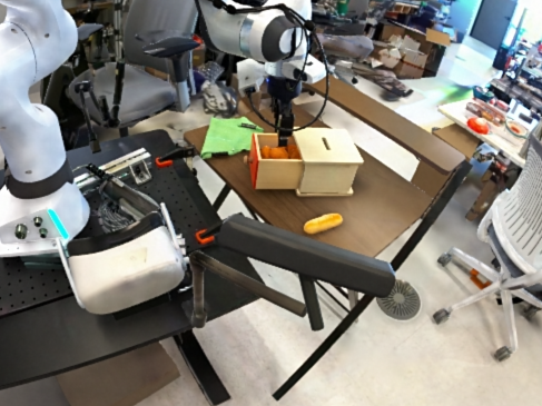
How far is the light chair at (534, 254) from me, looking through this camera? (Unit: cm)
98.9 cm.
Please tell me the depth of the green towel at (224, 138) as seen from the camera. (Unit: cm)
98.1 cm.
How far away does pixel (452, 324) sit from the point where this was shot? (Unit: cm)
138.9 cm.
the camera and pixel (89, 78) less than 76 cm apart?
No.
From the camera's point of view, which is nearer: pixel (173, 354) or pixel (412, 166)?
Pixel (173, 354).
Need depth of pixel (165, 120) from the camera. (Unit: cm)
230.3 cm.
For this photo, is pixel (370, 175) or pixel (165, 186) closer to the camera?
Pixel (165, 186).
